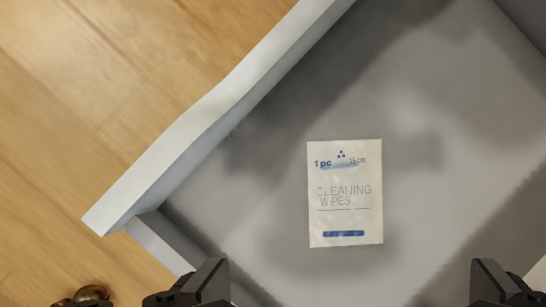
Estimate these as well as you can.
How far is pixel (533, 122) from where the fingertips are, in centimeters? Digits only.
29.4
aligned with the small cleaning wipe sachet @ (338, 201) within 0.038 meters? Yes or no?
Yes.
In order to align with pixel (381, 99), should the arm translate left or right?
right
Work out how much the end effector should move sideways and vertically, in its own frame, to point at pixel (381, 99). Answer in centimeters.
right 2.5, up 6.2
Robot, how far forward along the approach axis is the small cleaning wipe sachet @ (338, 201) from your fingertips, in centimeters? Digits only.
21.9
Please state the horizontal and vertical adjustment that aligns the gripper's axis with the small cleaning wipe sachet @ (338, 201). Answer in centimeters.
left 0.8, down 1.4
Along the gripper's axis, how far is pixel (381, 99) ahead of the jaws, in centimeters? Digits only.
23.7
